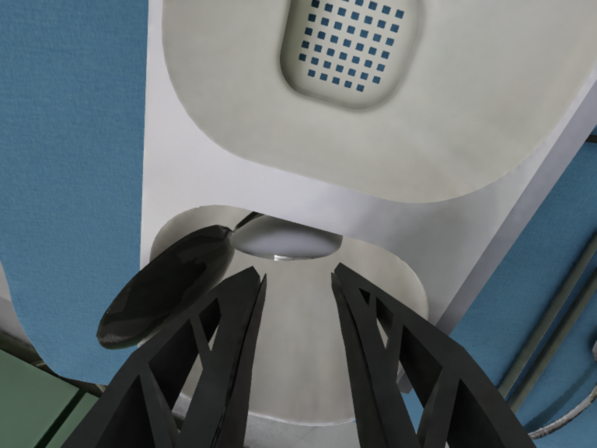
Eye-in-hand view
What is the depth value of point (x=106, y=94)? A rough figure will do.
About 18 cm
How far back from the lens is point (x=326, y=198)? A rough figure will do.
About 7 cm
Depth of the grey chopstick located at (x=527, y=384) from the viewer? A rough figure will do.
About 25 cm
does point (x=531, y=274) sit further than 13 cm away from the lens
Yes
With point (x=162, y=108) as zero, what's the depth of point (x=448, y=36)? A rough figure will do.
About 6 cm
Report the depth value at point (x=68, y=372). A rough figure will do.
About 31 cm
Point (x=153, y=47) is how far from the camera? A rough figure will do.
About 6 cm
